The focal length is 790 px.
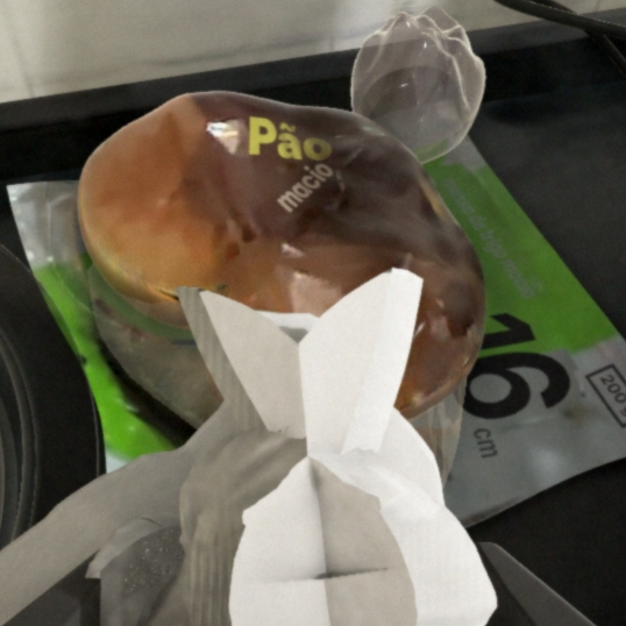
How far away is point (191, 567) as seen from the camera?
0.253 ft

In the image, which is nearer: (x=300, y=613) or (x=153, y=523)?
(x=300, y=613)

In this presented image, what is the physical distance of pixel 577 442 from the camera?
334 millimetres

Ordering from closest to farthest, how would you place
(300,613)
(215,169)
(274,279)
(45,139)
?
(300,613)
(274,279)
(215,169)
(45,139)

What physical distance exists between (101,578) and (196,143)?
0.867 feet

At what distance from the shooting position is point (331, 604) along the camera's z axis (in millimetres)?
74

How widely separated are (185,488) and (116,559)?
15 millimetres

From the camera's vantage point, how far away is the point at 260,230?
12.48 inches

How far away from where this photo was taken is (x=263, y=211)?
322mm

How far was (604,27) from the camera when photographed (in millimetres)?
345

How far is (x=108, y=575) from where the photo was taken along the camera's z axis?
9.6cm

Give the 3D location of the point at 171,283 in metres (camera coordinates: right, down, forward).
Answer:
(-0.057, -0.012, 0.321)

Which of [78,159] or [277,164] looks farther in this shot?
[78,159]

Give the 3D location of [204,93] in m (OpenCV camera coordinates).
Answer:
(-0.048, -0.097, 0.353)

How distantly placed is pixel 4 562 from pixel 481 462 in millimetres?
235

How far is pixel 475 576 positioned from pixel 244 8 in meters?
0.382

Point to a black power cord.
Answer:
[516, 0]

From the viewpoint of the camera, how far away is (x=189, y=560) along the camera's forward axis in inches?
3.06
